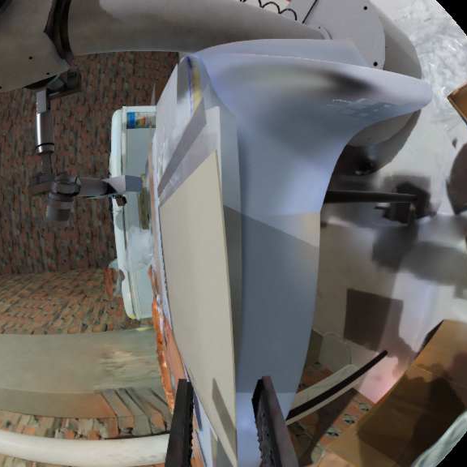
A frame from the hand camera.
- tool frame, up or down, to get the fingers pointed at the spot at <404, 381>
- down
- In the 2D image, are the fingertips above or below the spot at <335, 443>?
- above
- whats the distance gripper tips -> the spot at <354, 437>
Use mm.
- 299 mm
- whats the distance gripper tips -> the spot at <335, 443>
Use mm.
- 284 mm
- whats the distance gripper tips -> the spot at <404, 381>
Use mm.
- 332 mm
